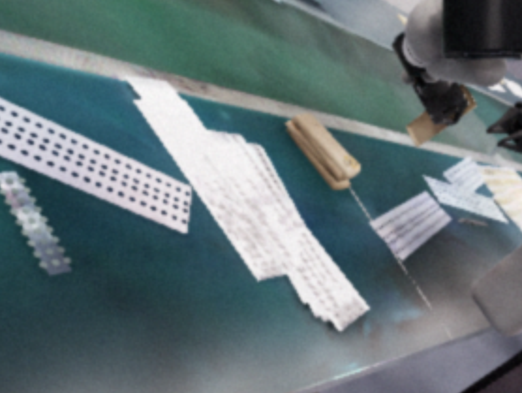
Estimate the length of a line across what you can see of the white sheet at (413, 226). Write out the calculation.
True span ≈ 7.6 cm
Edges: (398, 207), (425, 240)
Apparent span = √((425 − 398)² + (240 − 207)²) = 43 px
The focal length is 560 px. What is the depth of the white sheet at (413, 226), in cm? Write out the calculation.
Depth = focal length × true span / apparent span = 560 × 7.6 / 43 = 99.0 cm
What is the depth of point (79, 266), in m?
0.491
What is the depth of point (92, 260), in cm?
50.4
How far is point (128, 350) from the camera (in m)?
0.466
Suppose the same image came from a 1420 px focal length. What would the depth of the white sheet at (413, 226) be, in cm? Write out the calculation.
Depth = focal length × true span / apparent span = 1420 × 7.6 / 43 = 251.0 cm
